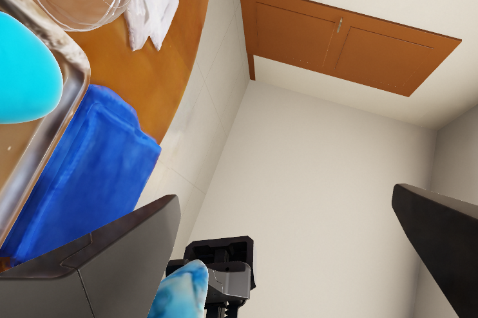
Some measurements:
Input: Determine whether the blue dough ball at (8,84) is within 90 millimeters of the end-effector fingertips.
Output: no
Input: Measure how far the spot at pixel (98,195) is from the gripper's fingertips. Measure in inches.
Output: roughly 9.1 inches
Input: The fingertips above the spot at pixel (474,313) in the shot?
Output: yes
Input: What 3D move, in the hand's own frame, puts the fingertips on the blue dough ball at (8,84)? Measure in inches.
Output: 5.1 inches left / 1.7 inches up / 1.7 inches forward
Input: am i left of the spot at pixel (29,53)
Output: no
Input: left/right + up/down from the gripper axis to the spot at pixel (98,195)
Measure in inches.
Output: 6.5 inches left / 2.7 inches down
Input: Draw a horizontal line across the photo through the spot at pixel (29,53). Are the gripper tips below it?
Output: yes
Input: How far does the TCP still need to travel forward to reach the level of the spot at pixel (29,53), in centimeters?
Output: roughly 5.4 centimeters
